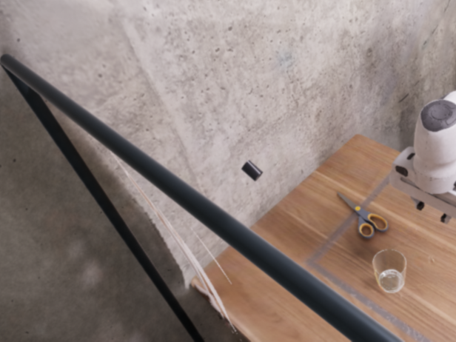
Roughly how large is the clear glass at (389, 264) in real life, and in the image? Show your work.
Physical size ≈ 10.4 cm
Edge pixels: (389, 249), (389, 292)
Apparent size = 292 - 249 = 43 px
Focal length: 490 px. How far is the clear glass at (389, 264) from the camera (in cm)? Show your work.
Depth = focal length · physical size / apparent size = 490 · 10.4 / 43 = 118.5 cm
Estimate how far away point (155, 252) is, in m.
1.204
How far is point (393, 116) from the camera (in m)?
1.749
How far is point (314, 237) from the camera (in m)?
1.355
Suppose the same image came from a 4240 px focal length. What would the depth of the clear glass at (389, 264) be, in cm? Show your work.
Depth = focal length · physical size / apparent size = 4240 · 10.4 / 43 = 1025.5 cm
